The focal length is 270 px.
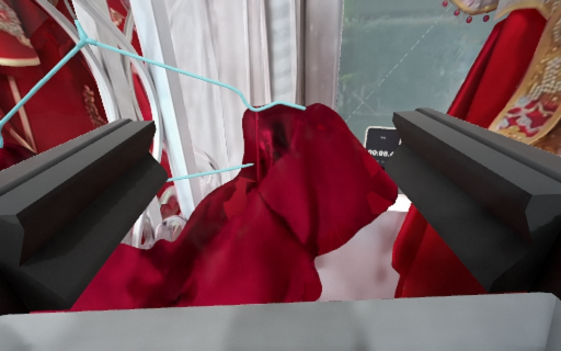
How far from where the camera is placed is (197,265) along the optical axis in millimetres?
250

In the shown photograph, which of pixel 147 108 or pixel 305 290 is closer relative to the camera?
pixel 305 290

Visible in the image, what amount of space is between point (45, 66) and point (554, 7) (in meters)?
0.617

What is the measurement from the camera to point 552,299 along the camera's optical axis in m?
0.025

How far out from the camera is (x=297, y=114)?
25.9 cm

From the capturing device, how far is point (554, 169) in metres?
0.047

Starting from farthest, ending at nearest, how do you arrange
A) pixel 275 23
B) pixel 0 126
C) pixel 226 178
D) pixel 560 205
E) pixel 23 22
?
pixel 226 178 > pixel 275 23 > pixel 23 22 > pixel 0 126 > pixel 560 205

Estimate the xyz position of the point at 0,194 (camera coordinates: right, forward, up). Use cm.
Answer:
(-4.8, 4.6, -0.3)

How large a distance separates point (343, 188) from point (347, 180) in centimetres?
1.3

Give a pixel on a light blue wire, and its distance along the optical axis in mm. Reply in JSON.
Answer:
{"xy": [87, 40], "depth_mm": 218}

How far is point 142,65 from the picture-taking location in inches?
11.74

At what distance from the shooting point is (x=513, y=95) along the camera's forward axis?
0.283 metres

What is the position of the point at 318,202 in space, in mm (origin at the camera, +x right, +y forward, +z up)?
(40, 288, -29)

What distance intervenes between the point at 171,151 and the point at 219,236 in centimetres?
15.8

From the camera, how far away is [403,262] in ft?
1.912

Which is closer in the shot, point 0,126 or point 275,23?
point 0,126

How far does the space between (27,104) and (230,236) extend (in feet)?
1.189

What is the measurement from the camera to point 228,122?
0.478 meters
